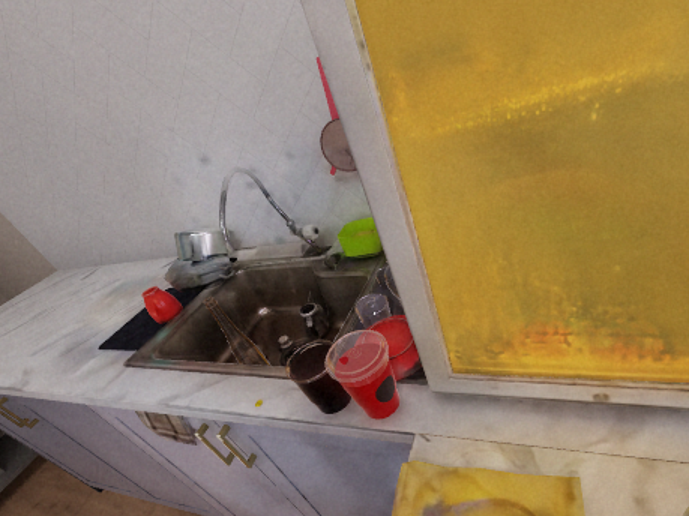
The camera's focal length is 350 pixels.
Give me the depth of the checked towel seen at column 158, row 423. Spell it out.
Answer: Eighty centimetres
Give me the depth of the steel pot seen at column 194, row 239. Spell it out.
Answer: One hundred fourteen centimetres
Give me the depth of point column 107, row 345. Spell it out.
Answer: One hundred two centimetres
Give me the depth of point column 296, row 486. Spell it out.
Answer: Eighty-one centimetres
